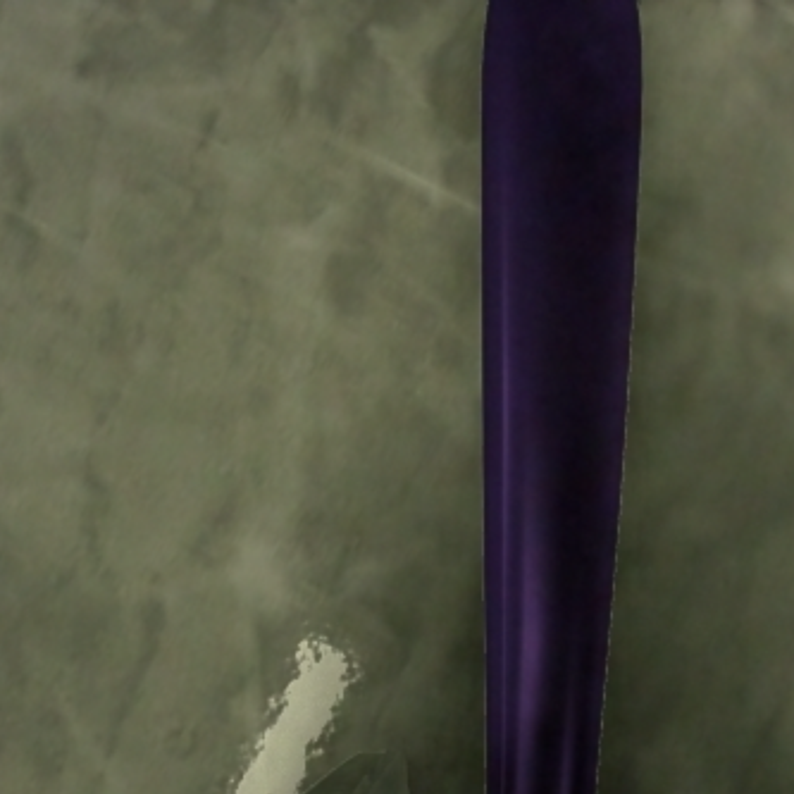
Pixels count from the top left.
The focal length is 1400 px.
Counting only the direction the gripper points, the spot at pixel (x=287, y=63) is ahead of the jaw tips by 6.8 cm.
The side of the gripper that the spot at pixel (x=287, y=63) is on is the left.
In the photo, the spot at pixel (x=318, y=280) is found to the left of the gripper.
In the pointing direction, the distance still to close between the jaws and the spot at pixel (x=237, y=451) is 3.6 cm.
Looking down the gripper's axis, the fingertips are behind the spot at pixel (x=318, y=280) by 5.0 cm.
